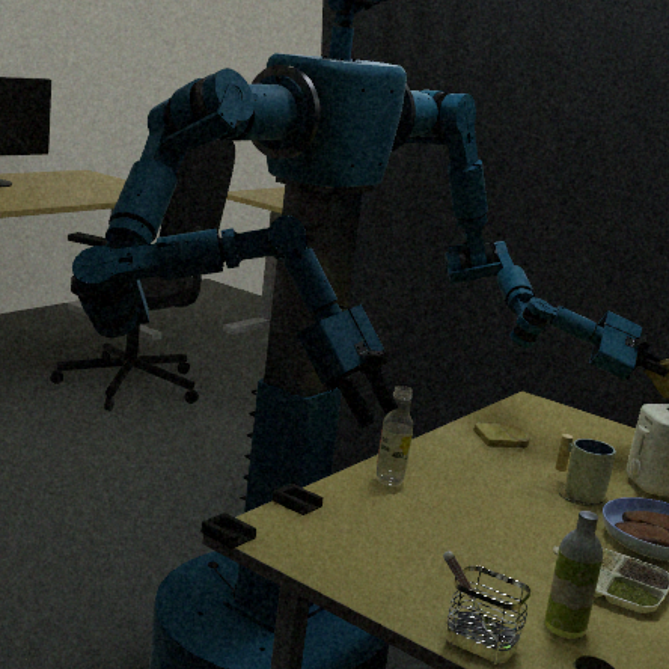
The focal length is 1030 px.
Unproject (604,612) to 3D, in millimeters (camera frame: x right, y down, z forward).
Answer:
(435, 447, 1677)

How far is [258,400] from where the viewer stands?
2.252 m

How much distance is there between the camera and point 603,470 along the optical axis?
2047mm

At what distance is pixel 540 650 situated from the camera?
5.075ft

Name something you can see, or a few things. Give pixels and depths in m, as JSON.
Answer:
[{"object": "green soda bottle", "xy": [580, 565], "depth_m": 1.547}, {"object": "clear bottle", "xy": [394, 427], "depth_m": 1.996}, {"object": "light blue plate", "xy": [644, 549], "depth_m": 1.865}, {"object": "white divided tray", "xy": [651, 580], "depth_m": 1.759}]

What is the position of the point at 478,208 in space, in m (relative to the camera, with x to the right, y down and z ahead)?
(0.339, -0.297, 2.445)

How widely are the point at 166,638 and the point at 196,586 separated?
20.6 cm

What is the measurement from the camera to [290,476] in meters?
2.234

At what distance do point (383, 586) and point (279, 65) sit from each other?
97.1cm

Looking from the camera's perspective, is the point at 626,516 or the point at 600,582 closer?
the point at 600,582

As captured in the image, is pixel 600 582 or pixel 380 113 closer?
pixel 600 582

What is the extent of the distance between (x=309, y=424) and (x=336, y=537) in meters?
0.437

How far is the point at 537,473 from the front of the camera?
218.9 cm

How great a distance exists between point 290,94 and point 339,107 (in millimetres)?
102

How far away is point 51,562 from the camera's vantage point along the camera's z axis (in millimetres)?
3000

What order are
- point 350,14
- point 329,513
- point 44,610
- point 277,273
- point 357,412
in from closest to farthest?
point 357,412
point 329,513
point 350,14
point 277,273
point 44,610

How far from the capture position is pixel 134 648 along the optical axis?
8.706 ft

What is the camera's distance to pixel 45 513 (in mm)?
3282
